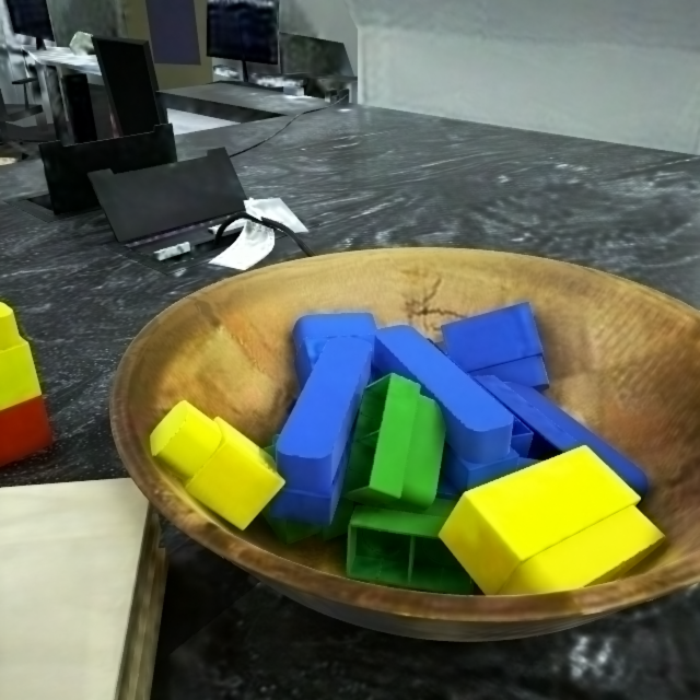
In this image, the depth of the black flat panel located at (216, 179) is roughly 902 millimetres.
By my estimate, the short blue brick located at (513, 352) is 472 millimetres from the camera.
The picture puts the green toy brick located at (383, 436) at a depth of 347 millimetres.
The direct distance between the short blue brick located at (513, 352) and the green toy brick located at (383, 436) works out to 163 millimetres.
Of the red-orange toy brick located at (25, 426) and the small yellow toy brick located at (230, 466), the shallower in depth is the small yellow toy brick.
The spot at pixel (221, 637) and the red-orange toy brick located at (25, 426) sit about 206 millimetres from each other.
Relative to the camera, the blue toy brick located at (312, 424) sits at a depth of 348 millimetres.
